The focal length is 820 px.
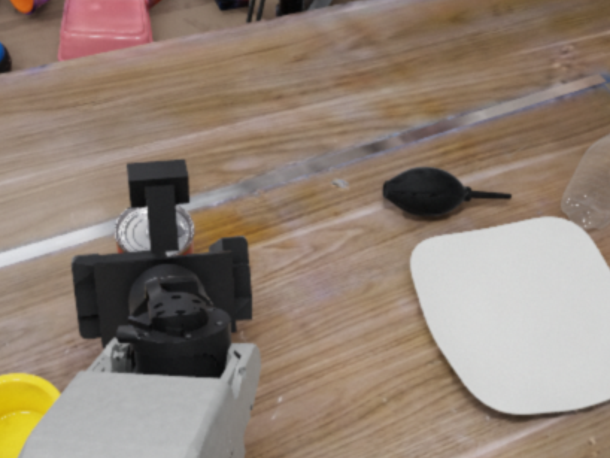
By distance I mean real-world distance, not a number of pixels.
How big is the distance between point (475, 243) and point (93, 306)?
40.7 centimetres

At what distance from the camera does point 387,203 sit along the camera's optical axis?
34.89 inches

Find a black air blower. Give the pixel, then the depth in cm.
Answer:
(419, 199), 84.1 cm

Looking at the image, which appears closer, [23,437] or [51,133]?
[23,437]

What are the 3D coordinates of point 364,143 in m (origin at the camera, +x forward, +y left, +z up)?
(0.944, -0.069, 0.098)

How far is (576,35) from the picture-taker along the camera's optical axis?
1130mm

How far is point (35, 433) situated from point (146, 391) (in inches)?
2.33

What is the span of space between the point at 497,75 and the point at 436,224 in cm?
28.3

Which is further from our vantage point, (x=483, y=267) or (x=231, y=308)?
(x=483, y=267)

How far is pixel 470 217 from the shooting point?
88.7 cm

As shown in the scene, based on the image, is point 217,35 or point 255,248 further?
point 217,35

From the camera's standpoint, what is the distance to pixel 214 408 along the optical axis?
418 millimetres

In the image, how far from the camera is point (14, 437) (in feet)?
2.186

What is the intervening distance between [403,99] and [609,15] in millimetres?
381

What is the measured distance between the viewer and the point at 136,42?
1.180 m

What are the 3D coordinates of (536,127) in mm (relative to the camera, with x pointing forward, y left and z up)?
(995, -280, 123)

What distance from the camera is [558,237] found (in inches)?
33.70

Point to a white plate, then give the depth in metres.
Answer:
(524,340), 0.782 metres

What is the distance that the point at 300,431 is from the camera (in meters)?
0.701
